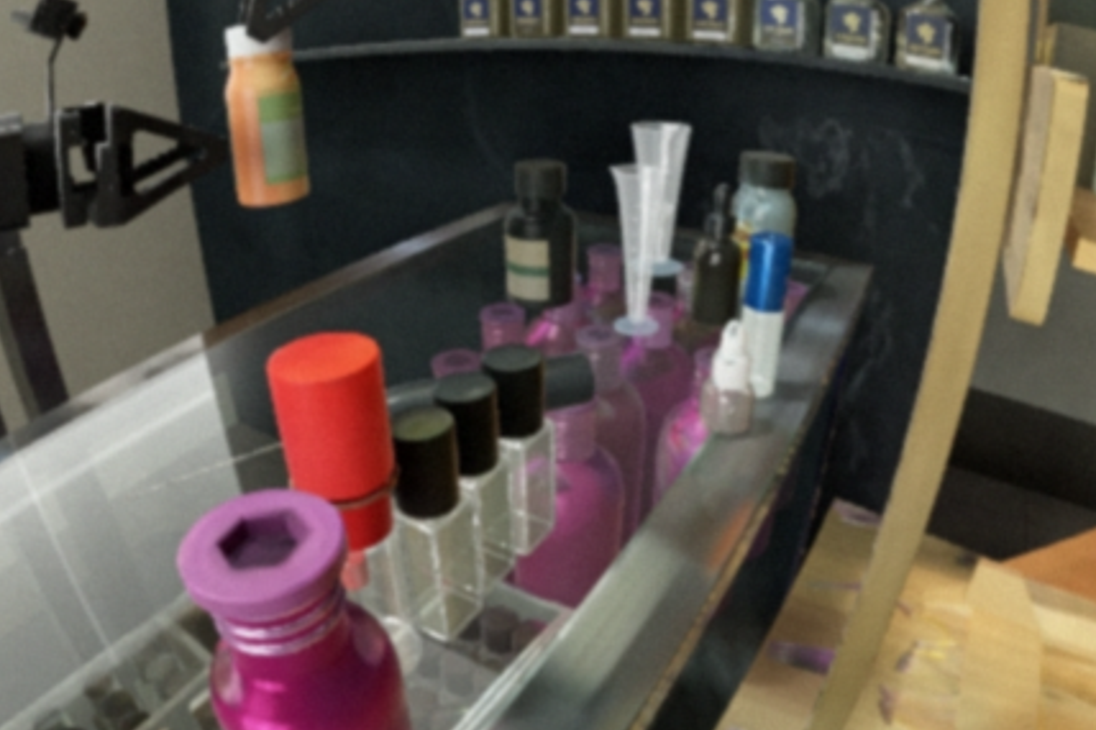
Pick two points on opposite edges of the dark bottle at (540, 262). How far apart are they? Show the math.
Actual span ≈ 8.1 cm
Opposite edges: (540, 199), (540, 309)
Span in pixels = 309 - 199 = 110 px
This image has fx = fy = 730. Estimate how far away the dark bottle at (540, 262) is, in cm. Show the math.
Distance from the camera = focal length · actual span / span in pixels = 730 · 8.1 / 110 = 53.8 cm
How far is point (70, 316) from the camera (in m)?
1.598
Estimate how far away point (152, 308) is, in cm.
180.9
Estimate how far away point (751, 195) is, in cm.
51.7
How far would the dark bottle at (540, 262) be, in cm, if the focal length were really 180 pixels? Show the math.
Distance from the camera = focal length · actual span / span in pixels = 180 · 8.1 / 110 = 13.3 cm
